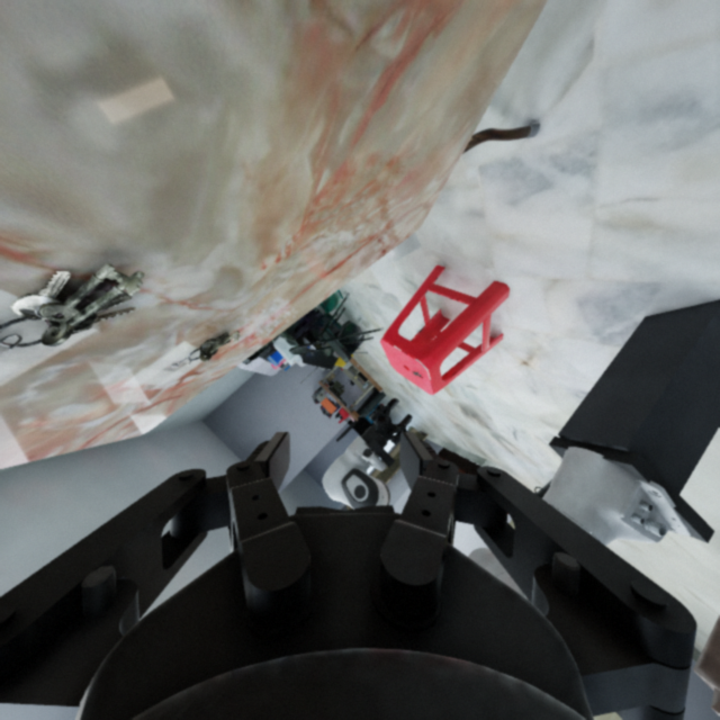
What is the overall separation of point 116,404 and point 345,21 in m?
0.528

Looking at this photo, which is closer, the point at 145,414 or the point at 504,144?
the point at 145,414

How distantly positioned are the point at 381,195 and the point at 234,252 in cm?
26.8

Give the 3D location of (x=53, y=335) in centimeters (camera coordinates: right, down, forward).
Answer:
(-24.9, -2.0, 20.0)

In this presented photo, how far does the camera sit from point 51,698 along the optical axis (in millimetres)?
40

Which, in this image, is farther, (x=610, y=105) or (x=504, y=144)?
(x=504, y=144)

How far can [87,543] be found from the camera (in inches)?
2.40

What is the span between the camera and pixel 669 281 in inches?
23.42

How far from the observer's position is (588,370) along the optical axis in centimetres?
95.2

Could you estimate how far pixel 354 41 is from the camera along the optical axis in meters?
0.190

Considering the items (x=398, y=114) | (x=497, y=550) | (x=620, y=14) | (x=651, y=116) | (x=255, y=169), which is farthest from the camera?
(x=651, y=116)

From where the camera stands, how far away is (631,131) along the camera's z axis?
18.79 inches

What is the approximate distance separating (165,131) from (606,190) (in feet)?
2.733

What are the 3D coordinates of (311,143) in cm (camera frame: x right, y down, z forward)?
(-4.7, -21.0, 23.8)

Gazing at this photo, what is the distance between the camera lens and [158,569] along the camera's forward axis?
72mm

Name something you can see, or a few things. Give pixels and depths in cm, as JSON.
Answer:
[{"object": "red plastic stool", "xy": [494, 293], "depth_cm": 94.1}]

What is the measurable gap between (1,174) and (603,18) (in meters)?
0.820

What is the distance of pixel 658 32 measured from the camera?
390mm
